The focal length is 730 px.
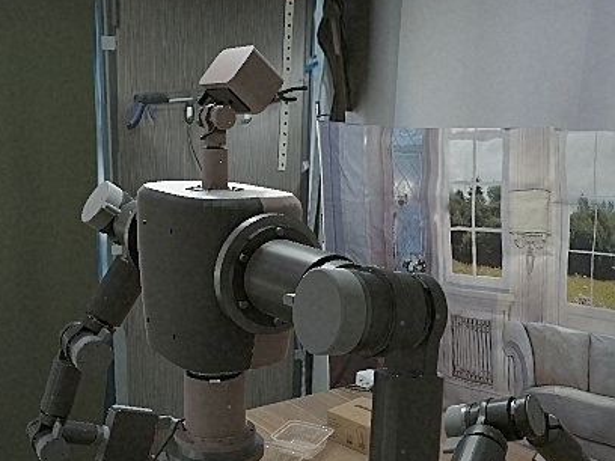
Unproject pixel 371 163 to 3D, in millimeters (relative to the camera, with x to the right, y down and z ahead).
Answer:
(198, -205, 2323)

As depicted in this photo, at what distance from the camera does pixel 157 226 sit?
1.08 m

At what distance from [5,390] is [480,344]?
72.27 inches

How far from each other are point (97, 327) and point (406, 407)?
2.693 ft

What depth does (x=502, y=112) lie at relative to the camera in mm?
2857

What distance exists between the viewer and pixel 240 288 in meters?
0.96

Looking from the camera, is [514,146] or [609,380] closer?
[609,380]

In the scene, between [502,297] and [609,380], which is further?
[502,297]

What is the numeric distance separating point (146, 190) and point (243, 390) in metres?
0.35

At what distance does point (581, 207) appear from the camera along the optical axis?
1788 millimetres

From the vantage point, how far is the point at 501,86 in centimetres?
286.1

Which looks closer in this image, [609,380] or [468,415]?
[468,415]

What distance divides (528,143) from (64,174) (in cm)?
180.9

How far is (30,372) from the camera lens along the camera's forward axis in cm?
283.4

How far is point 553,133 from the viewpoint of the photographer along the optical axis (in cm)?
183.2

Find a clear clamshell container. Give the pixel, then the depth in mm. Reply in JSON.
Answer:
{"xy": [299, 434], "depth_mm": 1961}

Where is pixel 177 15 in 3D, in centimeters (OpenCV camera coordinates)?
(-54.8, -89.3, 315.0)

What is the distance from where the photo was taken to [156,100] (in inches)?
120.84
